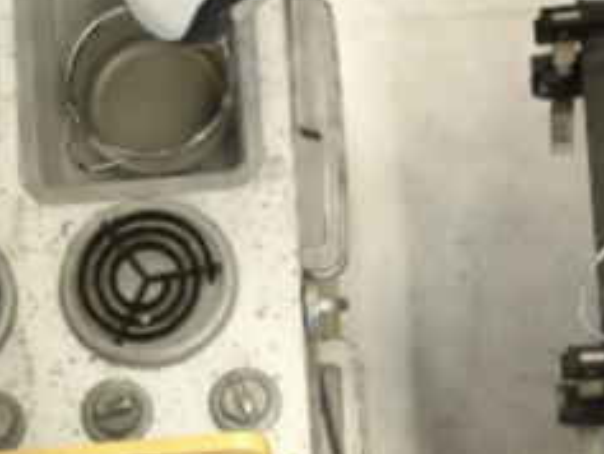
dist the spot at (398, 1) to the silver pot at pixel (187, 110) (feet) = 2.0
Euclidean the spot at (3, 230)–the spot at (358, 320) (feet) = 2.1
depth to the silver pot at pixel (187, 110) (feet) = 10.1
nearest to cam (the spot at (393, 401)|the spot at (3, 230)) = spot at (3, 230)
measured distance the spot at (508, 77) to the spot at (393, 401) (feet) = 1.1
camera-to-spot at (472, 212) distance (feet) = 11.7
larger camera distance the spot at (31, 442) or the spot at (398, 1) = spot at (398, 1)
